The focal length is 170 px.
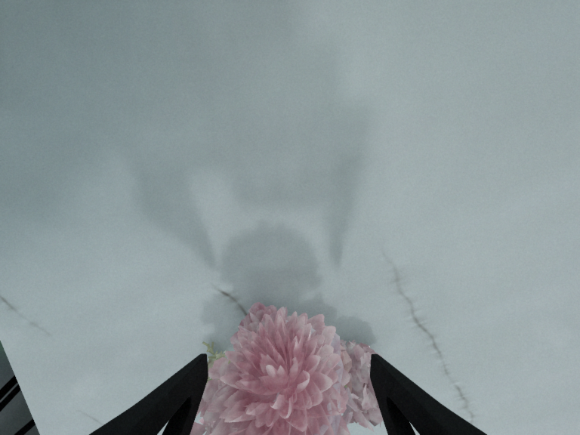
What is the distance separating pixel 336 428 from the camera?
6.7cm

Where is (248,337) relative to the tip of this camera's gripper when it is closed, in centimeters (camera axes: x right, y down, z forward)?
(-2.3, -0.5, 1.2)

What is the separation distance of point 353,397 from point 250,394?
0.076 m

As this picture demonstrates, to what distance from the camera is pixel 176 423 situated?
0.225ft

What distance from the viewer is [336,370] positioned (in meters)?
0.085

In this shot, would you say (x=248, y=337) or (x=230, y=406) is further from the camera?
(x=248, y=337)

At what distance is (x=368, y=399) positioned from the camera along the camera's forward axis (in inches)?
4.41

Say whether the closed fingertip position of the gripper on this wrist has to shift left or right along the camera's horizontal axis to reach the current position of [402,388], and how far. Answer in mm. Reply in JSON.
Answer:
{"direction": "right", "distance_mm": 41}

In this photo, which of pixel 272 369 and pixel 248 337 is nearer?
pixel 272 369

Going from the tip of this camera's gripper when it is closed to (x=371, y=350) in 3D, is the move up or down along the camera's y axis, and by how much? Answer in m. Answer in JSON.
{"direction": "down", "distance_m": 0.029}

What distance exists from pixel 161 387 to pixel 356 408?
0.089m

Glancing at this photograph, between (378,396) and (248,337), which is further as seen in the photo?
(248,337)

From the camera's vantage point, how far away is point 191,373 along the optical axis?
7.3 centimetres

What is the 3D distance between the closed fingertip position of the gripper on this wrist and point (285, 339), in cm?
1.2

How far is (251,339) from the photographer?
0.329 feet

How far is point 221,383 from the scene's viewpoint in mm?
93

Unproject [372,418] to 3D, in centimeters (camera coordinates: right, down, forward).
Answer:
(5.3, 12.8, 11.1)

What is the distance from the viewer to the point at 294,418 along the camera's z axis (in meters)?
0.071

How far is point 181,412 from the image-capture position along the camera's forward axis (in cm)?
7.1

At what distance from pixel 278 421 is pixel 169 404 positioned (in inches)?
1.73

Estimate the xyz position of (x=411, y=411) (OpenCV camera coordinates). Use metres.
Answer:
(0.041, 0.065, 0.059)

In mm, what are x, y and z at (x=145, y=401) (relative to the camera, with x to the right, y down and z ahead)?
(-47, 59, 56)

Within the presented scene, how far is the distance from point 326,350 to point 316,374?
0.43 inches

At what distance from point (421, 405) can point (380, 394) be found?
0.031m
